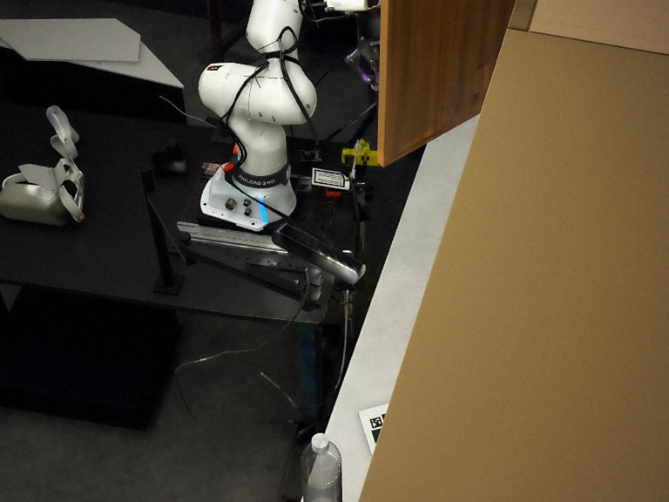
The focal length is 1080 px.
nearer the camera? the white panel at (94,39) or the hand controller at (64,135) The hand controller.
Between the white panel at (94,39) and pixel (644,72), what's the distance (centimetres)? Approx. 250 cm.
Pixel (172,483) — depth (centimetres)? Approx. 307 cm.
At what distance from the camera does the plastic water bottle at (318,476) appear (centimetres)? Approx. 185 cm.
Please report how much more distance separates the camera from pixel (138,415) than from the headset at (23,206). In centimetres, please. Approx. 51 cm.
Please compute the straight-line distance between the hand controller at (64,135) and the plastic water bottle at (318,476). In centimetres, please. Approx. 123 cm.
